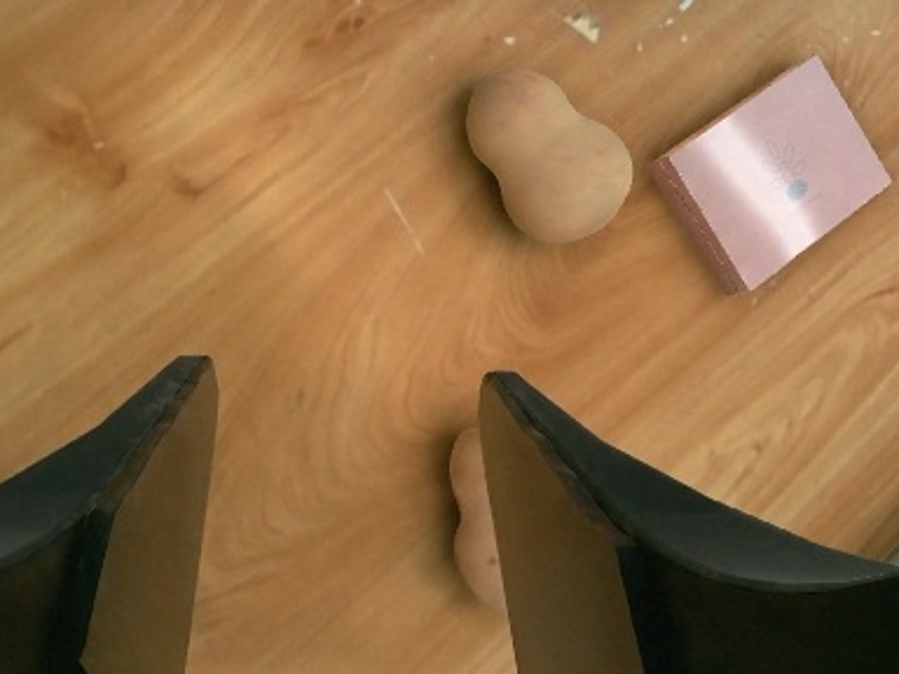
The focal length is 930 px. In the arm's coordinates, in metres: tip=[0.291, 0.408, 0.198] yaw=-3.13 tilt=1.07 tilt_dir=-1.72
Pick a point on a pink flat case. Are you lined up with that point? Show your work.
Pink flat case: at (769, 174)
Going straight down, the gripper lands at: (224, 390)
Error right in the picture ≈ 0.179 m
Error up in the picture ≈ 0.070 m
Picture right, in the arm's axes = (cos(yaw), sin(yaw)) = (cos(-3.13), sin(-3.13)) = (-1.000, -0.012)
Picture up, in the arm's axes = (-sin(yaw), cos(yaw)) = (0.012, -1.000)
Move = error right × picture right + error up × picture up = 0.179 × (-1.000, -0.012) + 0.070 × (0.012, -1.000) = (-0.178, -0.072) m
New position = tip + move = (0.291, 0.408) + (-0.178, -0.072) = (0.113, 0.336) m
Distance to move = √((-0.178)² + (-0.072)²) = 0.192 m
Lined up (within 0.02 m)? 0.192 ≥ 0.02, so no
